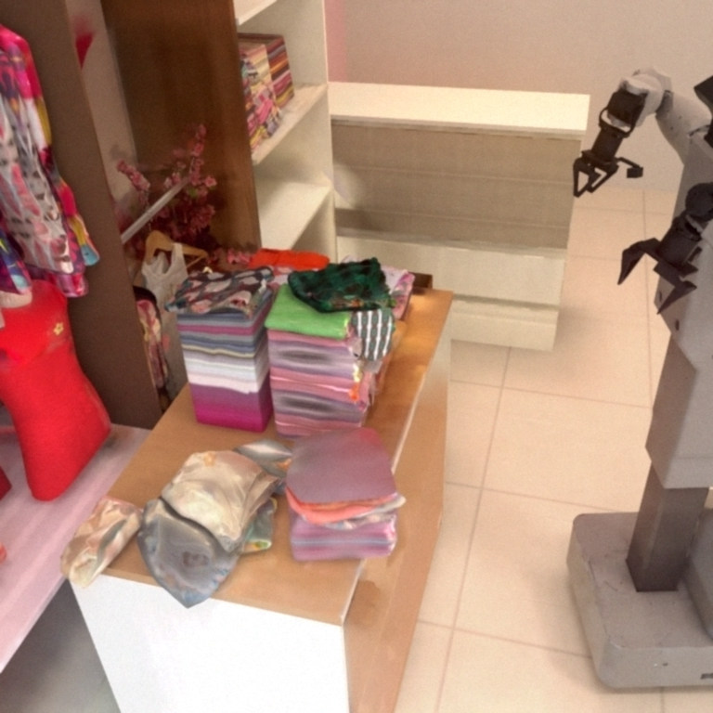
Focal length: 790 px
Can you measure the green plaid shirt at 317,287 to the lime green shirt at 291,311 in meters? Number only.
0.09
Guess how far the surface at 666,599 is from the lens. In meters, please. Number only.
2.30
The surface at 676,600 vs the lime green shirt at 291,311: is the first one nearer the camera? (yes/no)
No.
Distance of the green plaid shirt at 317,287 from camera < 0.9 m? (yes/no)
No.
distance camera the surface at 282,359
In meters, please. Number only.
1.67
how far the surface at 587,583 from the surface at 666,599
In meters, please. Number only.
0.22
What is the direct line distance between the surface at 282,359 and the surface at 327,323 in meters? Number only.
0.14
